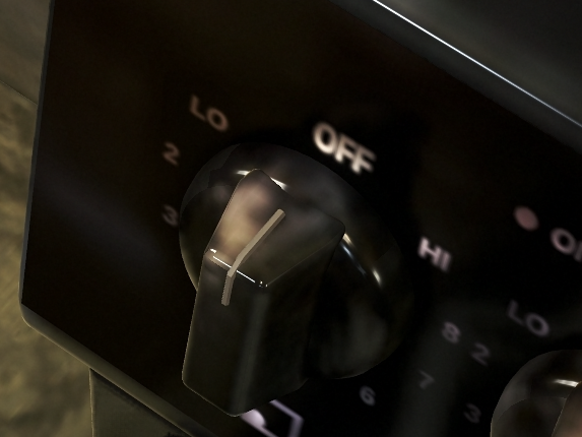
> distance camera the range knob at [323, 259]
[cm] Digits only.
51.5
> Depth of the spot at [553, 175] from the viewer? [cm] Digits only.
48.6
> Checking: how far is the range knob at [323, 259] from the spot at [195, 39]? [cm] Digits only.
4.8
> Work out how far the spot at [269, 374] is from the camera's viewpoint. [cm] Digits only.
53.3
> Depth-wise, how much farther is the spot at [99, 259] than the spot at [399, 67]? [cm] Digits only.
9.0
